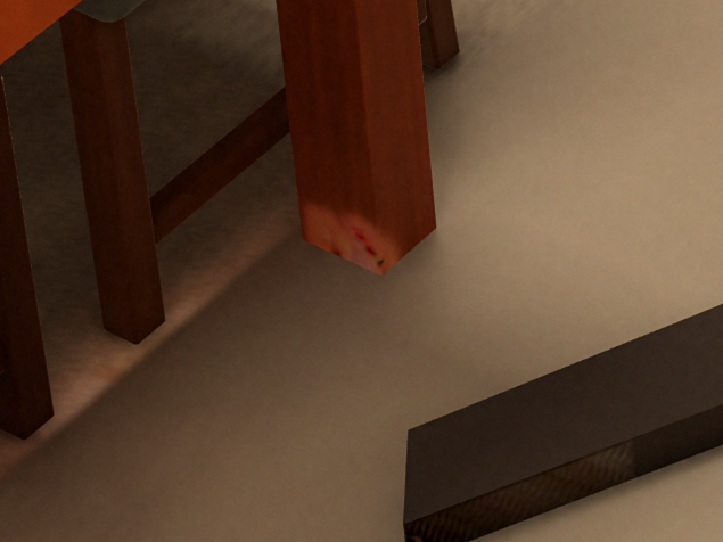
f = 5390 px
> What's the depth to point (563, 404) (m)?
3.94
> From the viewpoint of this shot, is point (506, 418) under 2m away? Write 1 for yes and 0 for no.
0
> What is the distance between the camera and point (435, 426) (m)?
3.94
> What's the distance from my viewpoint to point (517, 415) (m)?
3.94
